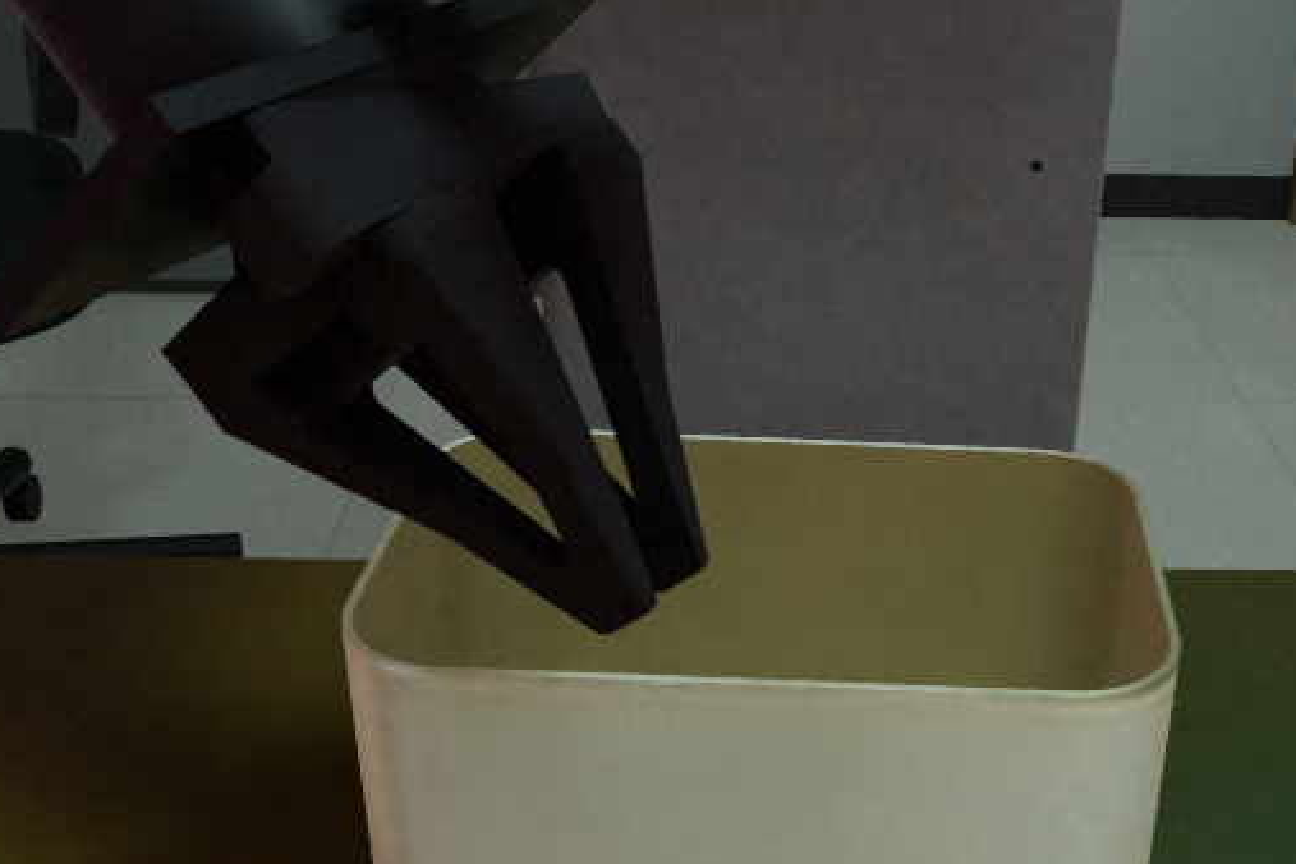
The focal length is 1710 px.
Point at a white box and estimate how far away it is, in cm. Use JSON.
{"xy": [995, 671], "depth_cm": 44.8}
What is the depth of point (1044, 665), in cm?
44.6
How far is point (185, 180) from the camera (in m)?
0.256
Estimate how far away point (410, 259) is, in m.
0.252
